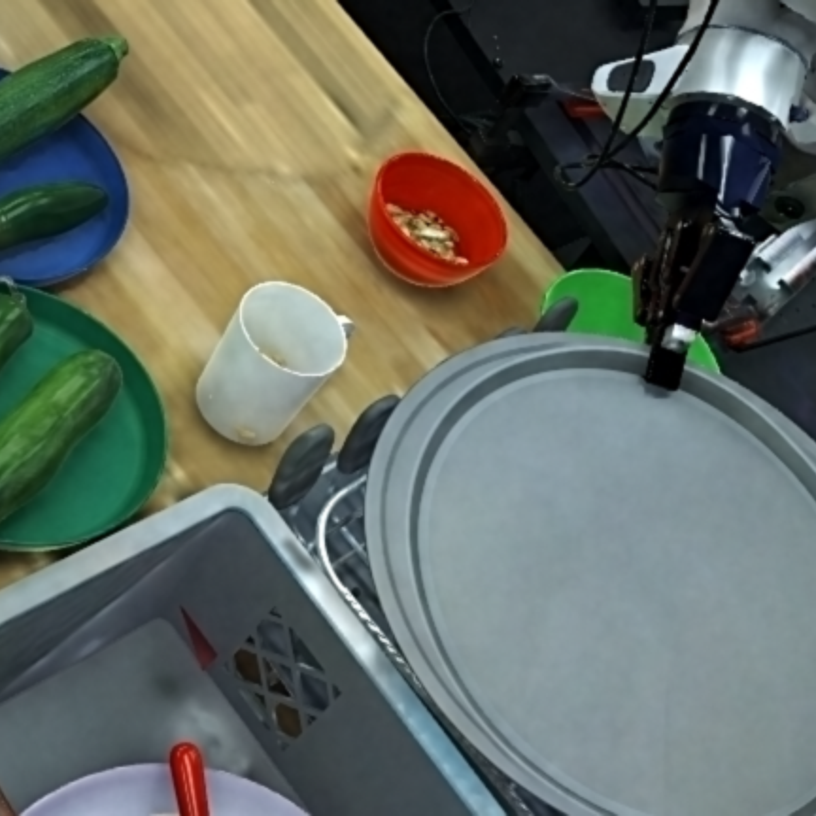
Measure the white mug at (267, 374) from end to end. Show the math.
Actual size ~ 10.6 cm
Endpoints: (232, 439), (312, 293)
Size in pixels = sqrt((312 - 232)**2 + (439 - 293)**2) = 166 px
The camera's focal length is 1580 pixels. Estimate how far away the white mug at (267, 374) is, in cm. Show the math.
Depth = focal length * actual size / size in pixels = 1580 * 10.6 / 166 = 100.9 cm
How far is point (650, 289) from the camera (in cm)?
104.2
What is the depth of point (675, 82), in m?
0.966
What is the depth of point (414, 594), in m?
0.827
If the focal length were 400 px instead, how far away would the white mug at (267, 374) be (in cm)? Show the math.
Depth = focal length * actual size / size in pixels = 400 * 10.6 / 166 = 25.5 cm
